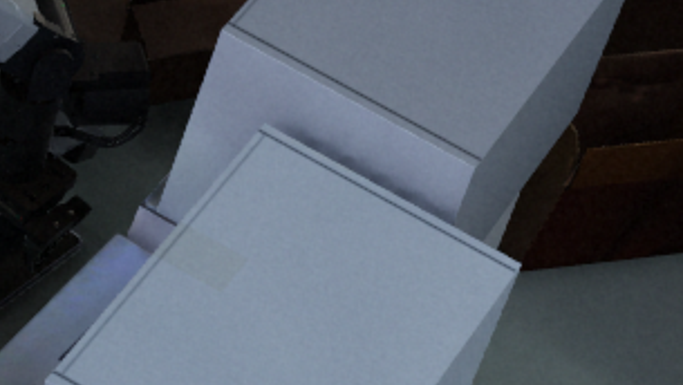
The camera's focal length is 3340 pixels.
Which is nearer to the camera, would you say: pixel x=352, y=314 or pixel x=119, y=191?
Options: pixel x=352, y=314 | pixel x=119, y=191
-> pixel x=352, y=314
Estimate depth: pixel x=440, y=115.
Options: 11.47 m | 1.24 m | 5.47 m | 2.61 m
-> 2.61 m
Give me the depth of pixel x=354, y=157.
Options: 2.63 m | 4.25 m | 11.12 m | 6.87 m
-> 2.63 m
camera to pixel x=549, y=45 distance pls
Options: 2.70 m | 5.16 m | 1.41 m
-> 2.70 m
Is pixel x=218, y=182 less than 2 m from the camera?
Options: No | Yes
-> No
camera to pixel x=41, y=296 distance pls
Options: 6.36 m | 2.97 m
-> 2.97 m
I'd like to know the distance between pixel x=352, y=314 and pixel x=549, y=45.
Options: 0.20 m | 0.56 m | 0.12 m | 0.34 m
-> 0.34 m
